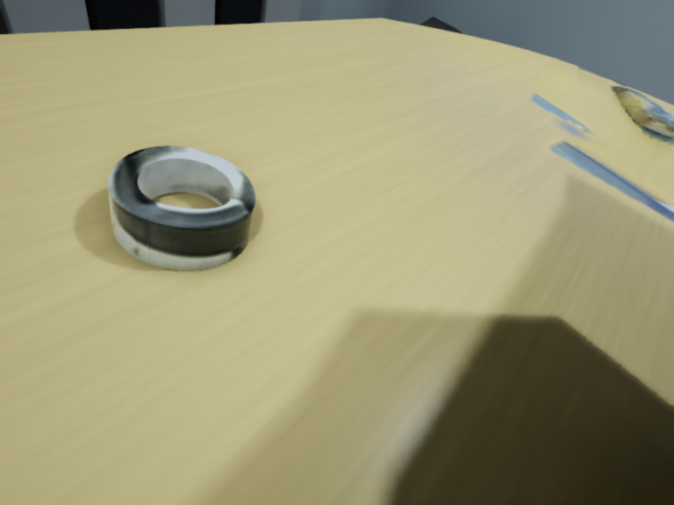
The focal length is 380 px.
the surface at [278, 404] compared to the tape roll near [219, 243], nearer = the surface at [278, 404]
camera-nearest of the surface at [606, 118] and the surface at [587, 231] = the surface at [587, 231]
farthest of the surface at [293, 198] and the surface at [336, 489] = the surface at [293, 198]
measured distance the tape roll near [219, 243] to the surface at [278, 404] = 6.5cm
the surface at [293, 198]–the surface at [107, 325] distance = 10.5cm
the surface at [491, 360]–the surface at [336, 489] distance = 8.6cm
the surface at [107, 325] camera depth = 13.1cm
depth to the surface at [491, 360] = 16.4cm
